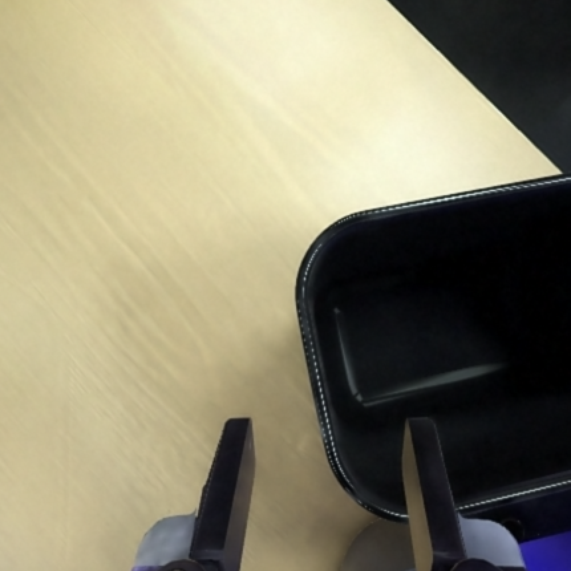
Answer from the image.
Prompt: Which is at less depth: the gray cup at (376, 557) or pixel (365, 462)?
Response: Pixel (365, 462).

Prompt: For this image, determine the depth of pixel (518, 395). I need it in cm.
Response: Approximately 31.9 cm.

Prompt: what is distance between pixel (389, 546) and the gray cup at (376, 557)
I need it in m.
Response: Approximately 0.012 m.

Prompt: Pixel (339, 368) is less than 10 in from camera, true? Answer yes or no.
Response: No.

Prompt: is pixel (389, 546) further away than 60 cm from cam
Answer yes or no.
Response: No.

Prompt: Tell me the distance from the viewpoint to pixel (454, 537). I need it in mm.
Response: Approximately 96 mm.

